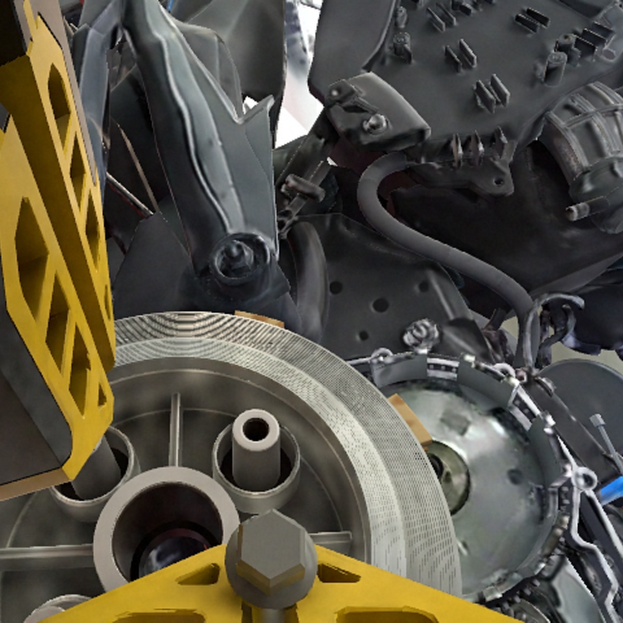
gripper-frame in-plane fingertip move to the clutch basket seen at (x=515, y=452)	right: 137 millimeters / down: 104 millimeters
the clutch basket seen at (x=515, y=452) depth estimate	295 millimeters
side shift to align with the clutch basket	right: 137 millimeters
